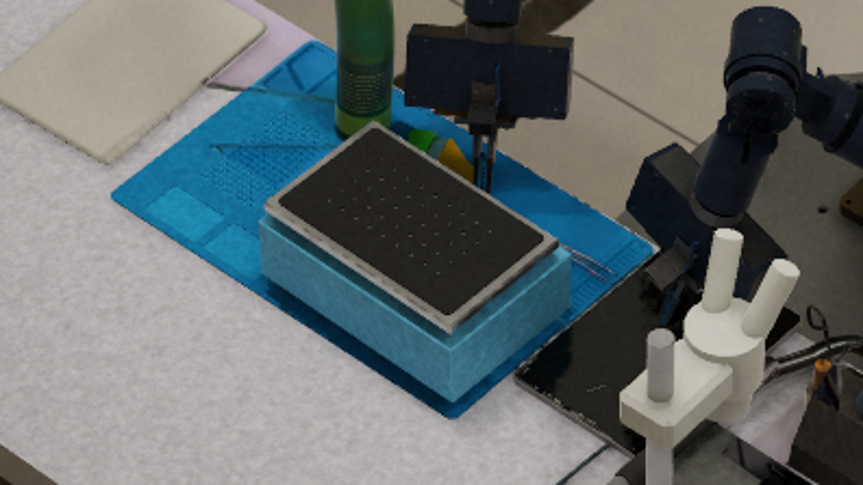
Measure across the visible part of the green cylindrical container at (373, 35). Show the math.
Actual size ≈ 5.7 cm
Edges: (337, 37), (395, 35)
Size in pixels = √((395 - 337)² + (37 - 35)²) = 58 px
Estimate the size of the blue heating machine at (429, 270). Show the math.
Actual size ≈ 27.6 cm
Edges: (294, 178), (531, 339)
Size in pixels = √((531 - 294)² + (339 - 178)²) = 287 px
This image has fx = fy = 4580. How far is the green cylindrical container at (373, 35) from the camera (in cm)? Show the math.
Depth = focal length × actual size / size in pixels = 4580 × 5.7 / 58 = 450.1 cm
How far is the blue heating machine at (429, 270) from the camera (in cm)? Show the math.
Depth = focal length × actual size / size in pixels = 4580 × 27.6 / 287 = 440.4 cm
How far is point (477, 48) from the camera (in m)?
4.463
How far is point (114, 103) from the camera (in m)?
4.640
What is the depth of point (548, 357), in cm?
439.2
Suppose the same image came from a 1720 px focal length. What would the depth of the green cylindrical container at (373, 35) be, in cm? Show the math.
Depth = focal length × actual size / size in pixels = 1720 × 5.7 / 58 = 169.0 cm
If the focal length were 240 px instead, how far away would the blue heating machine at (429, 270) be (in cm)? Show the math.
Depth = focal length × actual size / size in pixels = 240 × 27.6 / 287 = 23.1 cm
